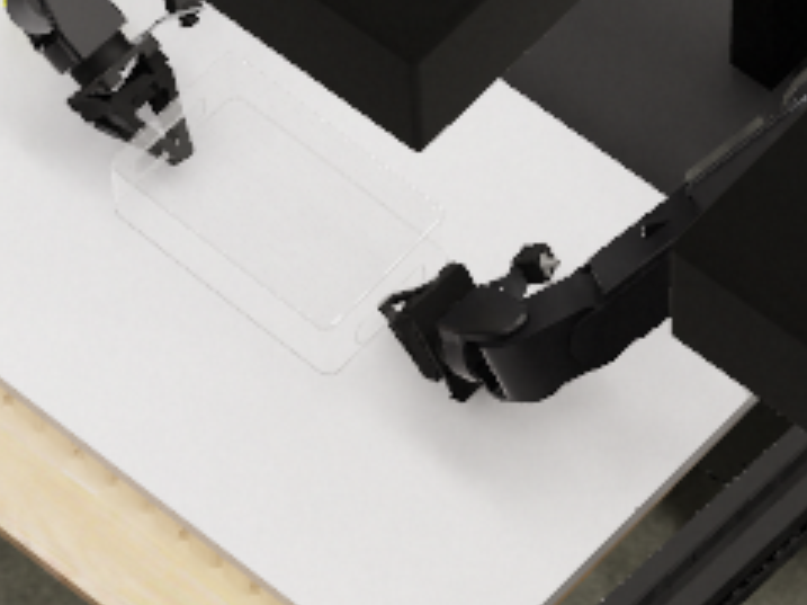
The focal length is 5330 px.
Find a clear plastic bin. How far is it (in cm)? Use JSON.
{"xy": [214, 190], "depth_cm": 441.0}
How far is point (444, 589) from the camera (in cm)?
428.8
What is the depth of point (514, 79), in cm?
503.7
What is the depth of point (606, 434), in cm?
437.1
